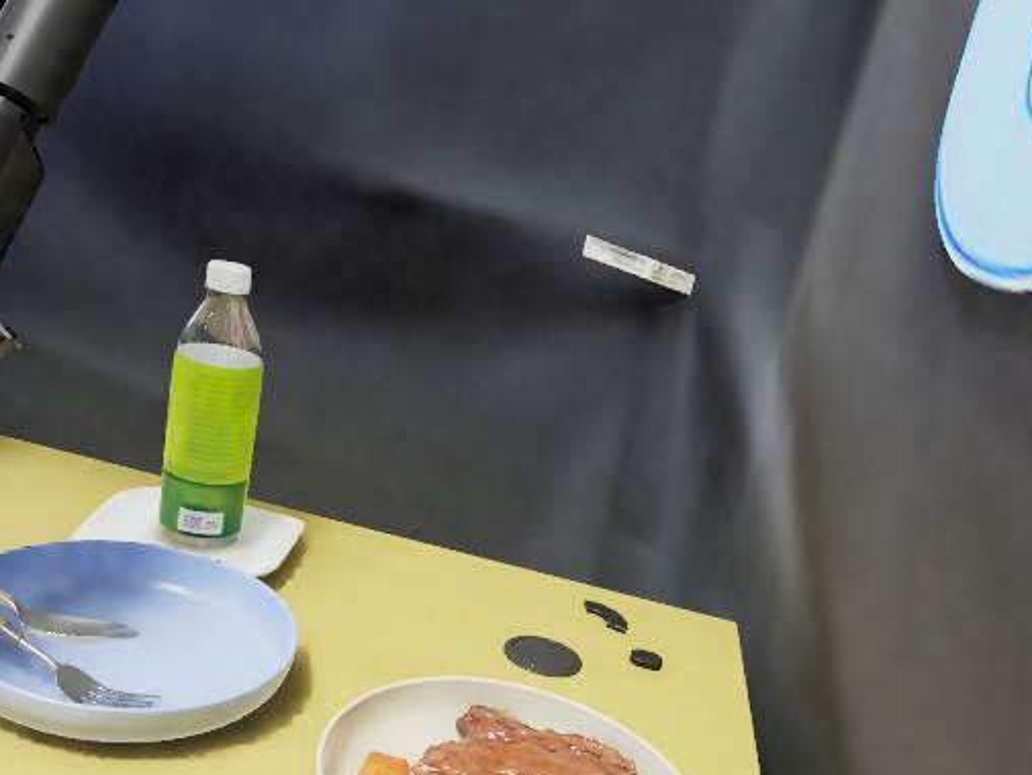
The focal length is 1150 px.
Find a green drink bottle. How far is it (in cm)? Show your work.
Location: (223, 373)
Endpoints: (167, 414), (254, 424)
Span in pixels = √((254 - 167)² + (424 - 414)²) = 88 px
True span ≈ 6.2 cm
Depth = focal length × true span / span in pixels = 1150 × 6.2 / 88 = 81.0 cm
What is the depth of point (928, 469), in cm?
64.5
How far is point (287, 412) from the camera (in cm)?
142.5
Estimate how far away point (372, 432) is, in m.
1.388
